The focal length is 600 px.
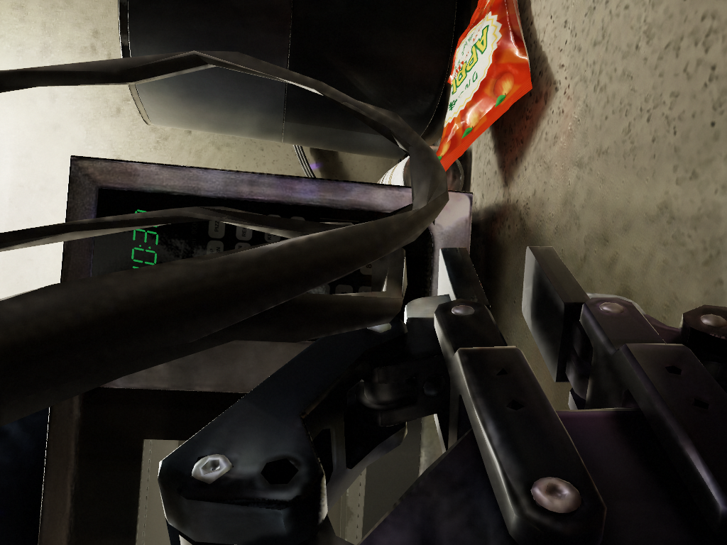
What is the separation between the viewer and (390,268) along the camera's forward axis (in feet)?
0.293

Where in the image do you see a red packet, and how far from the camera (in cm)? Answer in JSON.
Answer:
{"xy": [479, 96], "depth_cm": 38.2}

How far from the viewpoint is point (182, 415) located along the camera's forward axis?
0.362 meters

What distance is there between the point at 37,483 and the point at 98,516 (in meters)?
0.104

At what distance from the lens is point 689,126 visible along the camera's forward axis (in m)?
0.221

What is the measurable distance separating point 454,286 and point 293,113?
1.452ft

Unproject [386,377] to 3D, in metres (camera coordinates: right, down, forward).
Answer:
(0.005, 0.021, 0.120)

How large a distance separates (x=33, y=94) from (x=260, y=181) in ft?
1.635

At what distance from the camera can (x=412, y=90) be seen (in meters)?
0.513

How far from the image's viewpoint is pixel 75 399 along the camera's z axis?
35.4 cm

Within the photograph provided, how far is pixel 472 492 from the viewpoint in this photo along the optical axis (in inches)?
3.27

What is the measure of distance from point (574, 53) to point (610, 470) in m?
0.284

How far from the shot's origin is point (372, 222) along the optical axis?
0.176ft

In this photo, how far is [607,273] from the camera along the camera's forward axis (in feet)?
0.885

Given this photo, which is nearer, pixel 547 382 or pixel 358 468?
pixel 358 468

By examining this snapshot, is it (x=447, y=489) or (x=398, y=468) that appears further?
(x=398, y=468)

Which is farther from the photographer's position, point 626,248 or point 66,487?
point 66,487

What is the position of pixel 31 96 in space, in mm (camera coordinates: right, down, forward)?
(-398, -211, 714)
